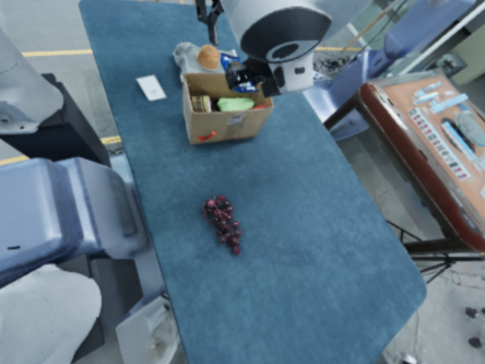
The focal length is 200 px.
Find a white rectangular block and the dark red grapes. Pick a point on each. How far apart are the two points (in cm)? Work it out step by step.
White rectangular block: at (154, 90), depth ≈ 64.9 cm
Dark red grapes: at (231, 239), depth ≈ 52.3 cm
Difference across the image ≈ 50.1 cm
Depth difference = 64.9 − 52.3 = 12.6 cm
Total distance = √(difference across the image² + depth difference²) = √(50.1² + 12.6²) = 51.7 cm
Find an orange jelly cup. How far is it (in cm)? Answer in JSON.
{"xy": [206, 55], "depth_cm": 66.8}
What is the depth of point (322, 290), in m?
0.562
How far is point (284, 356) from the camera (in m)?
0.469
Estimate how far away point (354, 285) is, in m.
0.598
